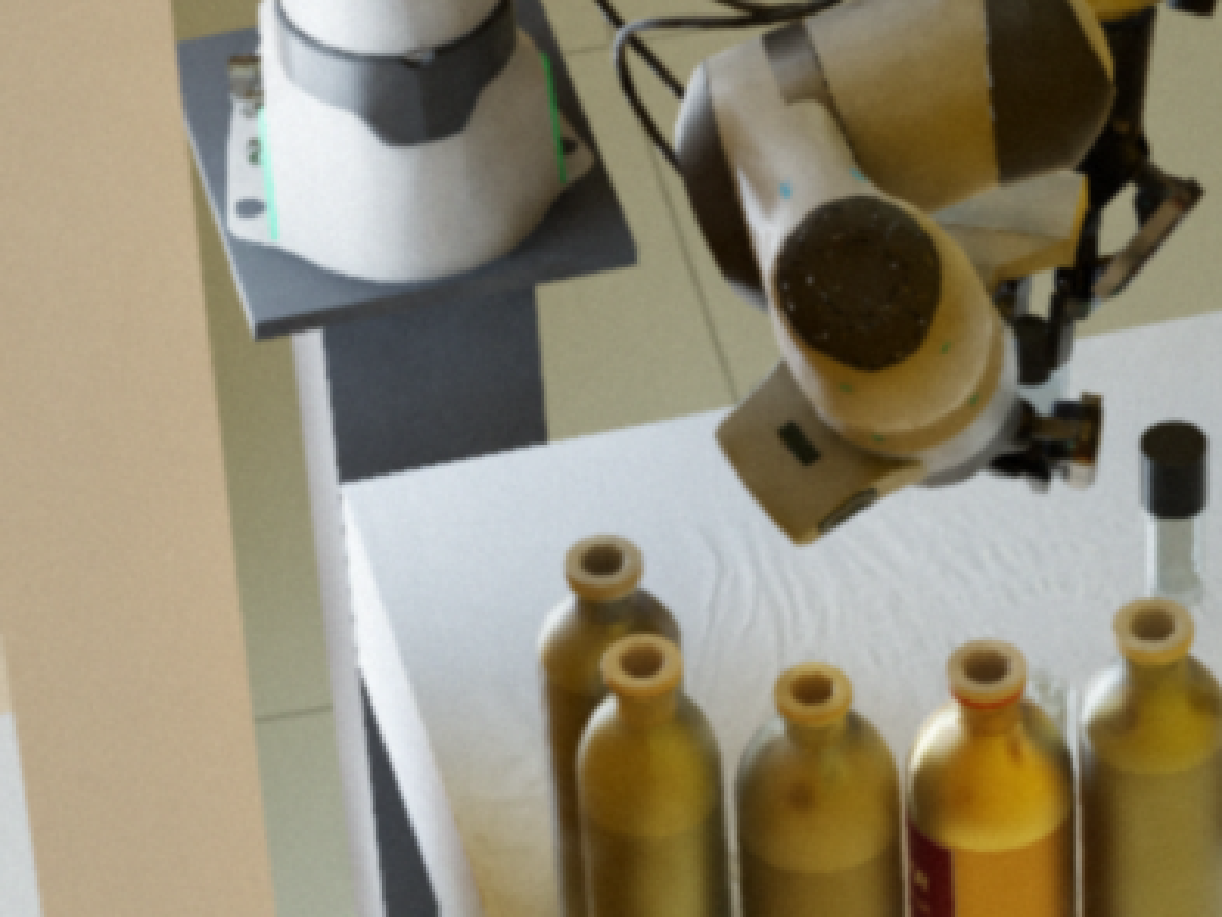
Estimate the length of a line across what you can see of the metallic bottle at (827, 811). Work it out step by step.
Real size ≈ 7.1 cm
Endpoints: (737, 811), (900, 811)
Apparent size = 900 - 737 = 163 px
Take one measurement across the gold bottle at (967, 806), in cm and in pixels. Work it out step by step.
Real size ≈ 7.4 cm
Endpoints: (905, 808), (1075, 804)
Apparent size = sqrt((1075 - 905)^2 + (808 - 804)^2) = 170 px
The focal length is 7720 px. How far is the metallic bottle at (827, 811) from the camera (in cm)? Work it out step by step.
Distance from the camera = focal length * real size / apparent size = 7720 * 7.1 / 163 = 336.3 cm
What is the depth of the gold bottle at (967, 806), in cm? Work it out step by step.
Distance from the camera = focal length * real size / apparent size = 7720 * 7.4 / 170 = 336.0 cm
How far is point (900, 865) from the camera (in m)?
3.365
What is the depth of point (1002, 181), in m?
3.234
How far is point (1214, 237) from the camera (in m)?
5.117
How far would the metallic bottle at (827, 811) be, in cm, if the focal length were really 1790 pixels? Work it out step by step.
Distance from the camera = focal length * real size / apparent size = 1790 * 7.1 / 163 = 78.0 cm
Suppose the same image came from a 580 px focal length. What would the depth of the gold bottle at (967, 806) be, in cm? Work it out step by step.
Distance from the camera = focal length * real size / apparent size = 580 * 7.4 / 170 = 25.2 cm
